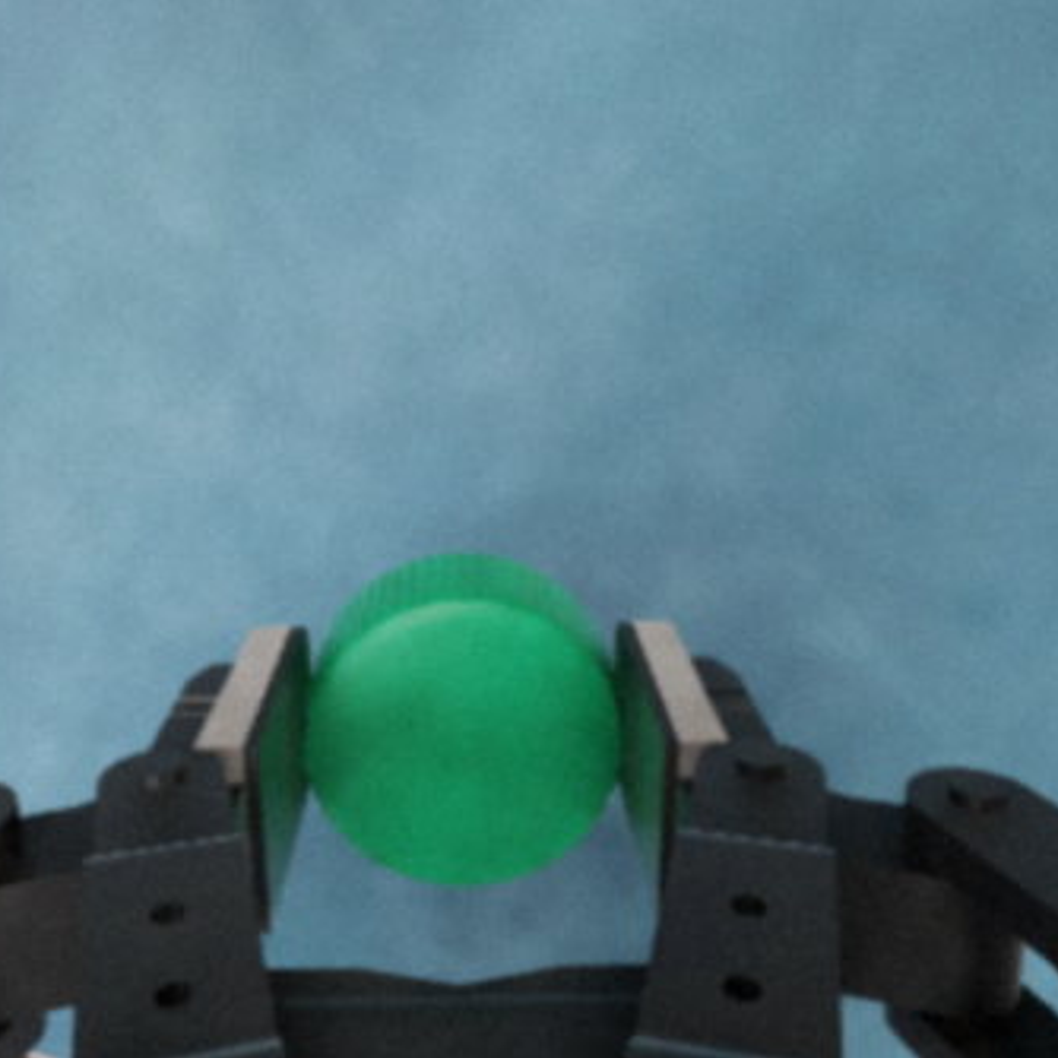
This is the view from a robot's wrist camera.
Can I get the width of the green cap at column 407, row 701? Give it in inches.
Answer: 1.6 in.
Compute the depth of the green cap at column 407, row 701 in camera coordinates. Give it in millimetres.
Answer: 144 mm.
